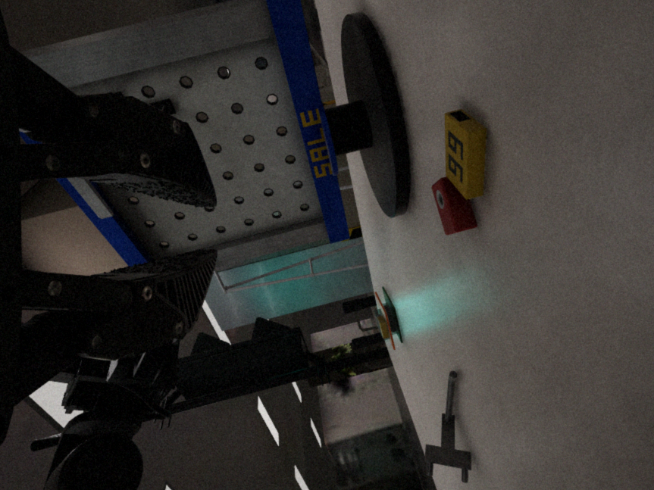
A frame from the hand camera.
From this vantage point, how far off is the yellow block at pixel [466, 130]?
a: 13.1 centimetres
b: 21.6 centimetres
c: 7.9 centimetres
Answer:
a
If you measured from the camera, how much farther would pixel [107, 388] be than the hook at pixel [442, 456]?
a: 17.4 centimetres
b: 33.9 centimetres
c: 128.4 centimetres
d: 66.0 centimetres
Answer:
a
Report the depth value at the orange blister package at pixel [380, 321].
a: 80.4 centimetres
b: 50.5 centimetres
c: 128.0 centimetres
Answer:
b
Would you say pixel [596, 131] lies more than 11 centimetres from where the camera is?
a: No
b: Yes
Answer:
a
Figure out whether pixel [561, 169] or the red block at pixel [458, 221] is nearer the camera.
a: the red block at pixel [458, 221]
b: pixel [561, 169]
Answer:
b
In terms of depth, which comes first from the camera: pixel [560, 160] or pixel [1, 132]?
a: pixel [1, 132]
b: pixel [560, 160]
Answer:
a
